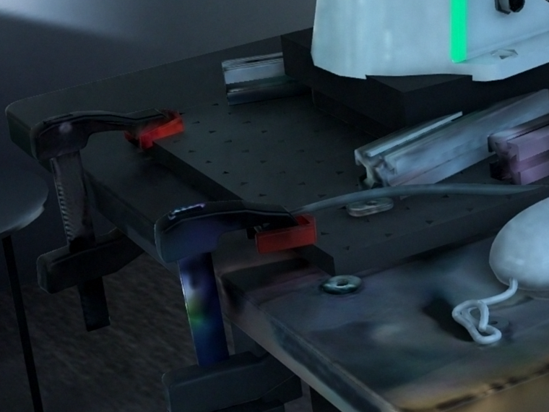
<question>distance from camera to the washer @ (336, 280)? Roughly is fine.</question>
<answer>0.86 m.</answer>
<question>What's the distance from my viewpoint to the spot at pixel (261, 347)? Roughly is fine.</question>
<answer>0.90 m.</answer>
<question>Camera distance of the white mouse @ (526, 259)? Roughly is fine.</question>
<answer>0.82 m.</answer>
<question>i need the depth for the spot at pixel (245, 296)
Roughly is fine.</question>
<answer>0.86 m.</answer>
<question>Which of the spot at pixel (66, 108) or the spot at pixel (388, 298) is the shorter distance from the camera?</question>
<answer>The spot at pixel (388, 298).</answer>
